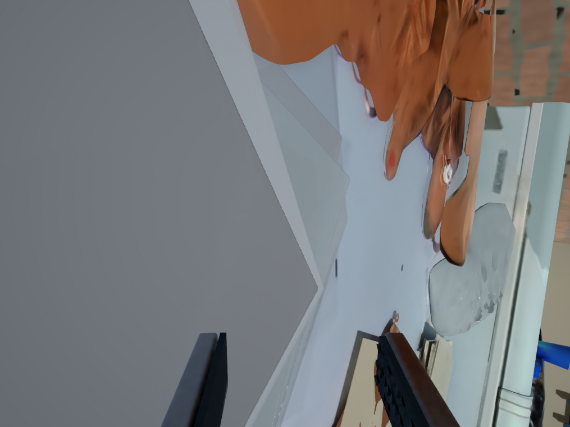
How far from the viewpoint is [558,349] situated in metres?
0.92

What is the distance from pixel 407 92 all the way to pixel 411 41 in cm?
5.1

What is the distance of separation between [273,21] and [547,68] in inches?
42.33

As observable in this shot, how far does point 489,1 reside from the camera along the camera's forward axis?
32.03 inches

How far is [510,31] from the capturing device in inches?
34.54

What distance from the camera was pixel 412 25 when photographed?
322 millimetres

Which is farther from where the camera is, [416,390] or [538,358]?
[538,358]

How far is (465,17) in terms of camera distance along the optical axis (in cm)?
41.9

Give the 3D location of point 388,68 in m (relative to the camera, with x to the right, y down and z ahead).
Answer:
(0.083, -0.117, 0.299)

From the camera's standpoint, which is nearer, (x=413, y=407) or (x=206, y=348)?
(x=413, y=407)

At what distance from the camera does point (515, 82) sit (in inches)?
41.36

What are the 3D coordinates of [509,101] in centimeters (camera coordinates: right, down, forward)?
(67.9, -34.1, 114.1)

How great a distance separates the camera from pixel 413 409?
0.10 metres

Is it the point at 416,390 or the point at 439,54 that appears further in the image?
the point at 439,54

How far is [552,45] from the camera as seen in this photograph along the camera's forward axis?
886 millimetres

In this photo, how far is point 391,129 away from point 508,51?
0.83m
